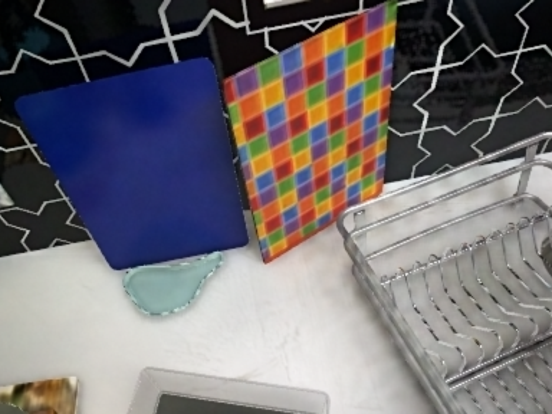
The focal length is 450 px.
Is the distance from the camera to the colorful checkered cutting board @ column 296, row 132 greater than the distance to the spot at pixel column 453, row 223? No
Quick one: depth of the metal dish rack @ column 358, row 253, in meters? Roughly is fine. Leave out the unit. 0.53
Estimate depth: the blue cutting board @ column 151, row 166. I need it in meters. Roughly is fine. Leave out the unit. 0.57
